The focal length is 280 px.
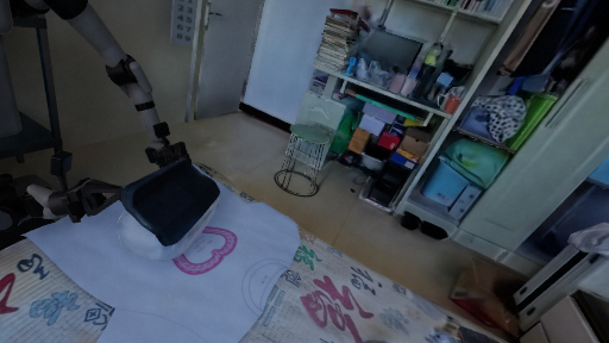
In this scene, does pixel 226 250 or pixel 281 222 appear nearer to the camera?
pixel 226 250

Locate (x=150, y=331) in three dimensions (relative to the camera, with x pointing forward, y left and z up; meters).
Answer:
(0.538, 0.323, -0.332)

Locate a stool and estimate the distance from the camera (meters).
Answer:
(318,135), 1.868 meters

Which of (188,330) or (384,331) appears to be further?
(384,331)

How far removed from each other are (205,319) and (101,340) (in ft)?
0.66

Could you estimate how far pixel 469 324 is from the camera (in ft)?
3.00

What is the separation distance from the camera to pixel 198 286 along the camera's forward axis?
66.6cm

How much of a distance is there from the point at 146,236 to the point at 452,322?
3.019 ft

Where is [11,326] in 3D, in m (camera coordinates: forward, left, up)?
(0.463, 0.555, -0.293)

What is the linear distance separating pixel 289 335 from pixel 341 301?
8.47 inches

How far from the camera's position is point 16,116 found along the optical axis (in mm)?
718

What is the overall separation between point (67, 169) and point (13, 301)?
11.14 inches

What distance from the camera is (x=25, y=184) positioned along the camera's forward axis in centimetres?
100.8

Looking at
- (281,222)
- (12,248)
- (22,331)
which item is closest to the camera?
(22,331)

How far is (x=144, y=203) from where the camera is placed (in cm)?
60.4

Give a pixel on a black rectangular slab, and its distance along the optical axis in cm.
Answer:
[157, 206], 62.3 cm

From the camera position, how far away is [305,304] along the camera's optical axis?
748 mm

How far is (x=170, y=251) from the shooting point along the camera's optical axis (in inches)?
26.05

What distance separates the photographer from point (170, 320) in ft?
1.87
